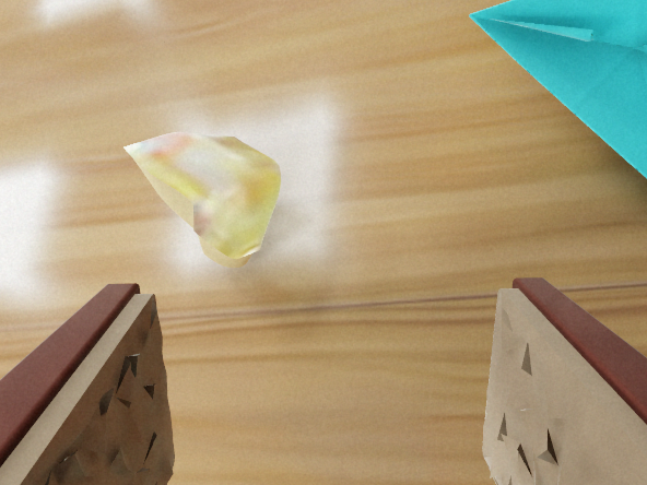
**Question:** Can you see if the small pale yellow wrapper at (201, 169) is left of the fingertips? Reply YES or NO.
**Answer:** YES

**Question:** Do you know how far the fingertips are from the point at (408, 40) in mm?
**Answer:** 281 mm

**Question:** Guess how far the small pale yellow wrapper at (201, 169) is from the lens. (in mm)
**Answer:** 264 mm

